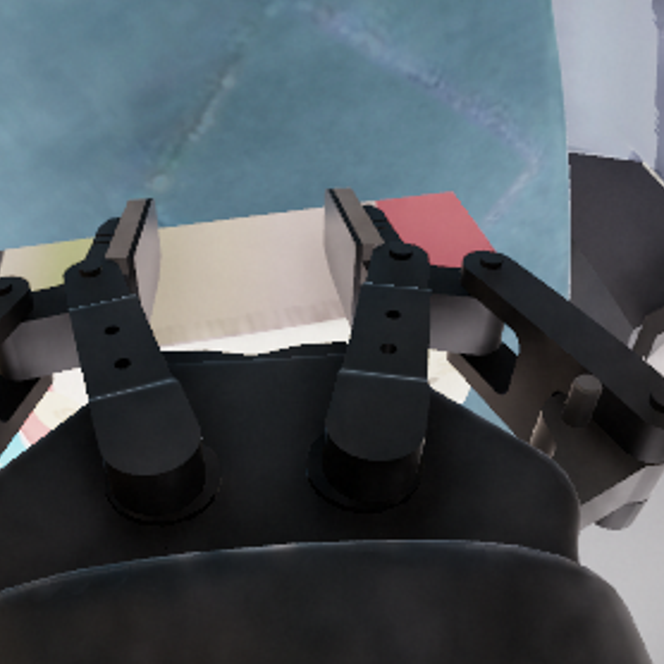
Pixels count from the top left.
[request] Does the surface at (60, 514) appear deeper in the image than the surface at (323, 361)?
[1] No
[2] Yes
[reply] 1
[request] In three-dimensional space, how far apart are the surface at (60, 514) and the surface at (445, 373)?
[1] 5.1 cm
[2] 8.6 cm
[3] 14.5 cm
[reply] 3
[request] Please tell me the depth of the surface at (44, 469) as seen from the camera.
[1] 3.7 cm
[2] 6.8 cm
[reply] 2
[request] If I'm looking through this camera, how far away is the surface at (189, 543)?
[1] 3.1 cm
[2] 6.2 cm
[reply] 2
